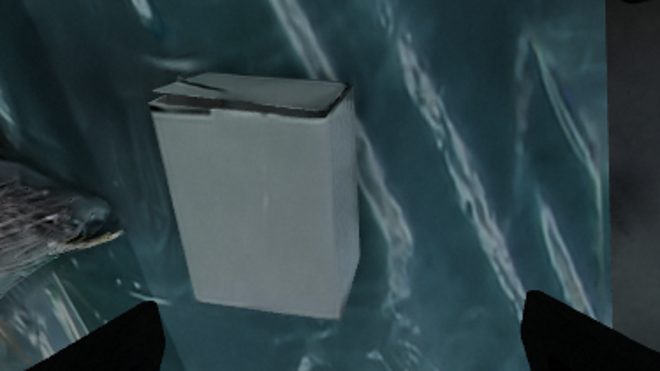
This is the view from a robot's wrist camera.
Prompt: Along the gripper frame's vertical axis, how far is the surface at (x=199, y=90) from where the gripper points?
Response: The up/down move of the end effector in its own frame that lines it up with the surface at (x=199, y=90) is 2.5 cm up.

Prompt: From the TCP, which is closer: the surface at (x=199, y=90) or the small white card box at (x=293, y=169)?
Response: Looking at the surface at (x=199, y=90) and the small white card box at (x=293, y=169), the one closer to the robot's fingers is the small white card box at (x=293, y=169).

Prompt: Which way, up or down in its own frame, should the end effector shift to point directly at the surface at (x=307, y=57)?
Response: To aim directly at the surface at (x=307, y=57), the end effector must shift, in its own frame, up.

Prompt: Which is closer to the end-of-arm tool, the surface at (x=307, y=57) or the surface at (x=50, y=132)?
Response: Given the surface at (x=307, y=57) and the surface at (x=50, y=132), the closer one to the gripper is the surface at (x=307, y=57).

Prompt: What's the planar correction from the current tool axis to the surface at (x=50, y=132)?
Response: Aligning the claw with the surface at (x=50, y=132) in the gripper frame takes 18.5 cm left and 2.2 cm down.

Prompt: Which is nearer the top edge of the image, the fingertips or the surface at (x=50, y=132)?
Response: The surface at (x=50, y=132) is nearer the top of the image than the fingertips.

